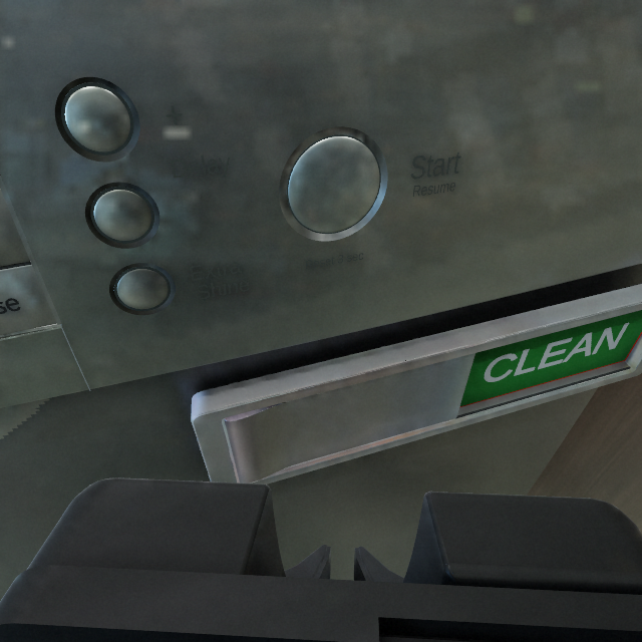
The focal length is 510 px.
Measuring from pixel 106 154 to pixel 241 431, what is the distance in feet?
0.292

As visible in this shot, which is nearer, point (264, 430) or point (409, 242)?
point (409, 242)

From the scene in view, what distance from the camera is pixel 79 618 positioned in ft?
0.125

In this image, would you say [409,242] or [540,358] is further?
[540,358]

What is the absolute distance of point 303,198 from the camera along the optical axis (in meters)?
0.102

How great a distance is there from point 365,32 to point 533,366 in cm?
14.1

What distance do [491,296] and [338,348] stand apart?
0.048 metres

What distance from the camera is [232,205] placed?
0.326ft

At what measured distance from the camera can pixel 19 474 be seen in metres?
0.150

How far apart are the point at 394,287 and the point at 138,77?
7.3 centimetres

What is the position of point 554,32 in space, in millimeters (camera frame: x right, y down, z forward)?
(46, -57, 101)

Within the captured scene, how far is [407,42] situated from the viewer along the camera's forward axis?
0.306ft

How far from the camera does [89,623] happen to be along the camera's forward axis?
1.49 inches

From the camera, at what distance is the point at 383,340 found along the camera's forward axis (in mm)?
165

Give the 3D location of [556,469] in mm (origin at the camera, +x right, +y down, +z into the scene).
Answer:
(168, 106, 364)

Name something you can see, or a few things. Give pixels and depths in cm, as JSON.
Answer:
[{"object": "dirty clean sign magnet", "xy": [487, 357], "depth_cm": 17.6}]

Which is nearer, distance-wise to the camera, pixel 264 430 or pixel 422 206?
pixel 422 206

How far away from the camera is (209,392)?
0.146 metres
